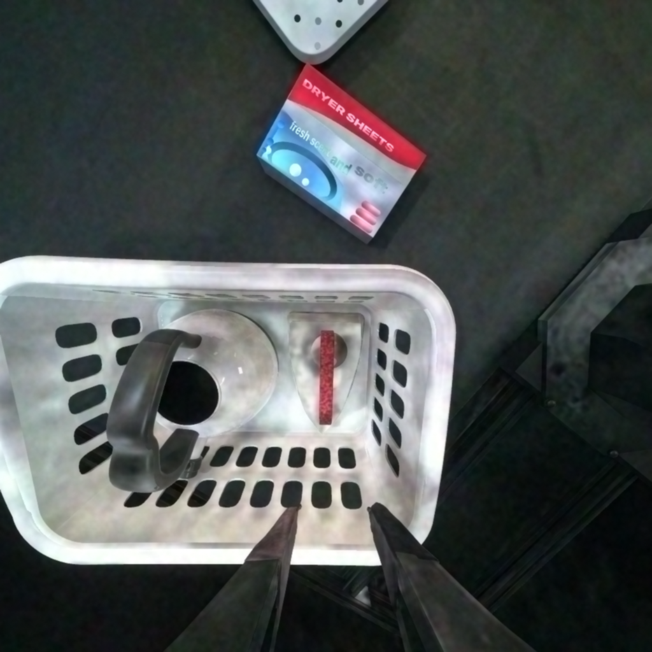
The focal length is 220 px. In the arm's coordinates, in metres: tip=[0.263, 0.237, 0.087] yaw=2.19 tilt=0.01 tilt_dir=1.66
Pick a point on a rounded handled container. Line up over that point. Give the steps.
Rounded handled container: pixel (211, 365)
Where the gripper would land: (329, 420)
Gap right in the image ≈ -0.090 m
Gap up in the image ≈ 0.042 m
Image right, in the arm's axes = (cos(yaw), sin(yaw)) = (cos(2.19), sin(2.19)) = (-0.580, 0.814)
Image up, in the arm's axes = (-sin(yaw), cos(yaw)) = (-0.814, -0.580)
Move = gap right × image right + gap up × image up = -0.090 × (-0.580, 0.814) + 0.042 × (-0.814, -0.580) = (0.018, -0.098) m
Goal = tip + move = (0.263, 0.237) + (0.018, -0.098) = (0.281, 0.139) m
Distance to move = √(0.018² + (-0.098)²) = 0.100 m
Lined up already (within 0.02 m)? 0.100 ≥ 0.02, so no
